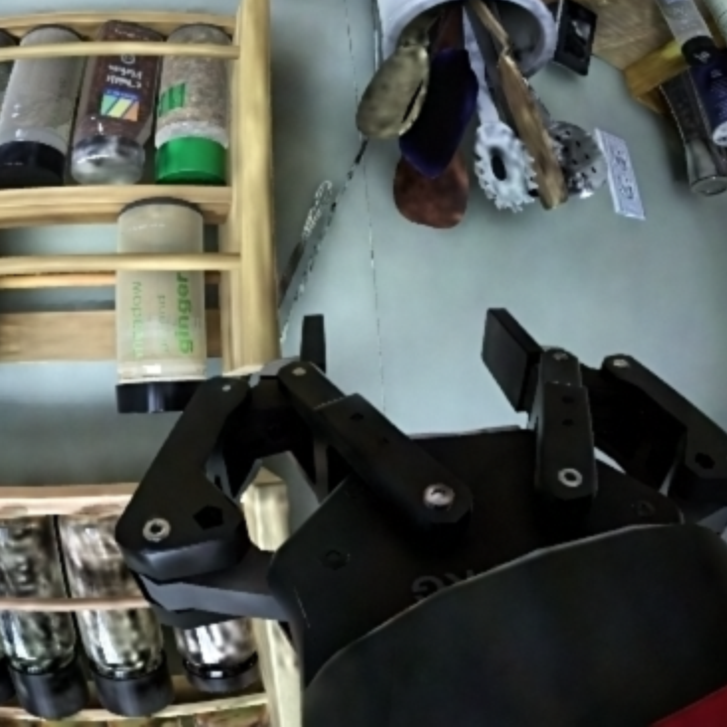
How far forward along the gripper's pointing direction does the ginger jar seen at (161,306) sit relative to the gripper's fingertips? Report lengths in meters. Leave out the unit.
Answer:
0.042
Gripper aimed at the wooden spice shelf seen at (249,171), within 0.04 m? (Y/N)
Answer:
N
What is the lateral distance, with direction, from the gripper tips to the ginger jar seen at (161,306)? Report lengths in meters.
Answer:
0.103 to the left
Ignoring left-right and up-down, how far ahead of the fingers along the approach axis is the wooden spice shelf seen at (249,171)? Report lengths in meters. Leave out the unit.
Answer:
0.072
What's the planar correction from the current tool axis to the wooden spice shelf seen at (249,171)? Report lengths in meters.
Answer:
0.063 to the left, 0.050 up
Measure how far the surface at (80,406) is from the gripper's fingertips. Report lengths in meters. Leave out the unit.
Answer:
0.205
